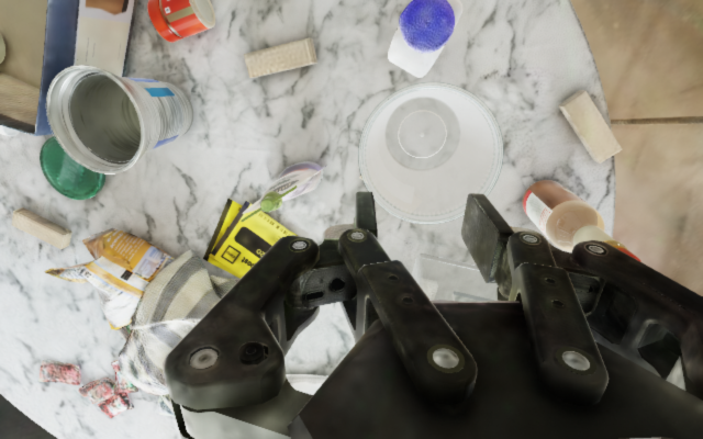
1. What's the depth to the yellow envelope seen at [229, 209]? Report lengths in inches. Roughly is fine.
20 in
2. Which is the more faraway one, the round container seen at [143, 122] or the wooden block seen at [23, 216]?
the wooden block
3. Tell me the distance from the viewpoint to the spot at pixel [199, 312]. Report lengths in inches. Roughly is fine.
19 in
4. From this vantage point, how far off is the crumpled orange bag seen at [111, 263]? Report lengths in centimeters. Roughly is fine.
48 cm
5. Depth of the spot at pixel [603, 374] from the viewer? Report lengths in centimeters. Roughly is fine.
7 cm
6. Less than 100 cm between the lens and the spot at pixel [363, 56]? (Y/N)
Y
